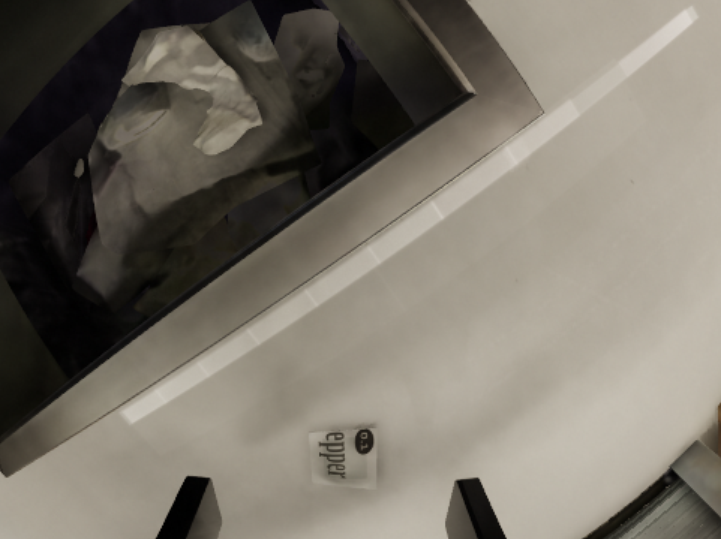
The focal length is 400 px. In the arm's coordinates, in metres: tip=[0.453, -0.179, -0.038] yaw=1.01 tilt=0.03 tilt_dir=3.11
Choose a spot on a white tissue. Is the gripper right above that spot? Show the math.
White tissue: at (183, 68)
Going straight down, the gripper lands at: (333, 455)
Gap right in the picture ~ -0.120 m
Gap up in the picture ~ 0.177 m
Picture right, in the arm's axes = (cos(yaw), sin(yaw)) = (cos(1.01), sin(1.01)) = (0.532, 0.847)
Picture up, in the arm's axes = (-sin(yaw), cos(yaw)) = (-0.847, 0.532)
Move = gap right * picture right + gap up * picture up = -0.120 * (0.532, 0.847) + 0.177 * (-0.847, 0.532) = (-0.214, -0.007) m
Goal = tip + move = (0.453, -0.179) + (-0.214, -0.007) = (0.239, -0.186) m
Distance to move = sqrt((-0.214)**2 + (-0.007)**2) = 0.214 m
Lined up (within 0.02 m)? 0.214 >= 0.02, so no
